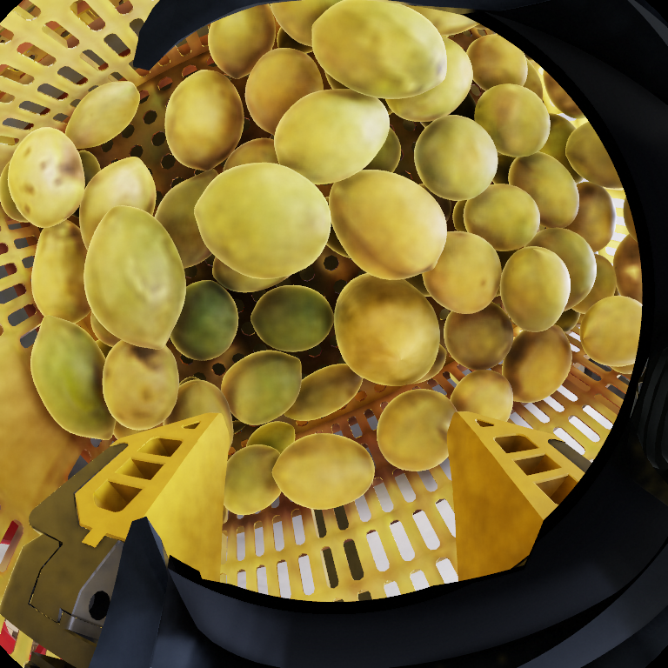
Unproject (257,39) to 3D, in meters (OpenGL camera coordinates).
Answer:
(-0.041, 0.158, -0.112)

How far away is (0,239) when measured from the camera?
0.118 meters

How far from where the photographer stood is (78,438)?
0.489 feet

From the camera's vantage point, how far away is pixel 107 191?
0.425 ft

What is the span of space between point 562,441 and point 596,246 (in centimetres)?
20.7

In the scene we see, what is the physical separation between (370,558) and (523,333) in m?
0.179

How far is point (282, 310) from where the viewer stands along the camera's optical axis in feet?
0.615

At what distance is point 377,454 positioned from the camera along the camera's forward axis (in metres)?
0.221

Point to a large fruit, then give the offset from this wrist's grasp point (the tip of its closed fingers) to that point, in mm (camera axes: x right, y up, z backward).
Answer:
(408, 336), offset (39, 29, -68)

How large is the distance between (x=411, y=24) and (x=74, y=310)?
231 mm

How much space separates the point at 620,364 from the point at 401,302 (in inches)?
5.86

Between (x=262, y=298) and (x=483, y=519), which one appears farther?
(x=262, y=298)

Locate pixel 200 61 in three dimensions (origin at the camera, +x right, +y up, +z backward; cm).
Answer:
(-9.2, 18.9, -14.6)

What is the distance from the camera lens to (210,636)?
0.012 metres

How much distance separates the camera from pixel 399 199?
0.131 metres

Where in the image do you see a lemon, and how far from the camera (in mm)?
[404, 64], 87 mm

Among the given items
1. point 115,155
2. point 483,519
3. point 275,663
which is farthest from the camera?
point 115,155

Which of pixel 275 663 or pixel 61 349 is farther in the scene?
pixel 61 349

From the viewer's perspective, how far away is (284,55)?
11.6 cm
